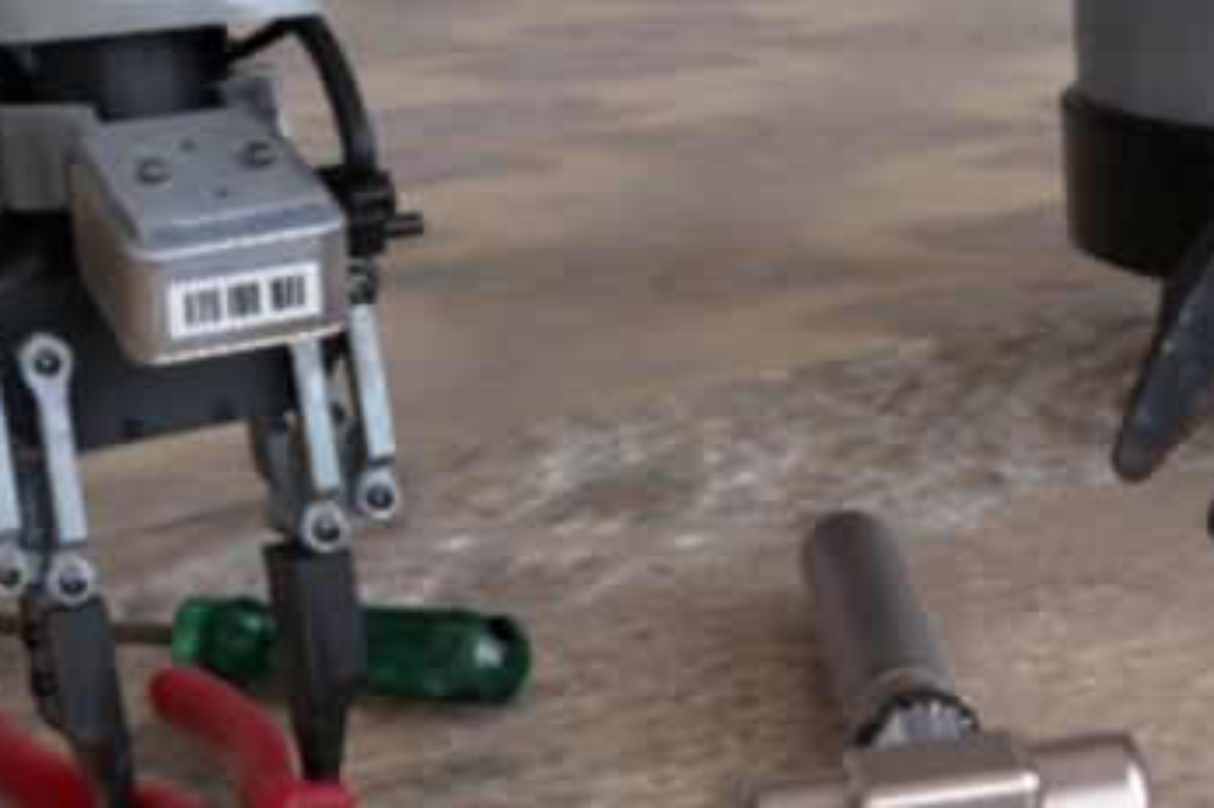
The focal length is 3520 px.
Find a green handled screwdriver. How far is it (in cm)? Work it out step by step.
Position in the image: (411, 659)
Edges: (440, 705), (448, 605)
Apparent span = √((448 - 440)² + (705 - 605)²) = 100 px
Physical span ≈ 2.4 cm
Depth = focal length · physical span / apparent span = 3520 · 2.4 / 100 = 84.5 cm
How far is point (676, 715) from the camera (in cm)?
82.6
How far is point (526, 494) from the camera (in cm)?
104.0
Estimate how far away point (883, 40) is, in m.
2.26
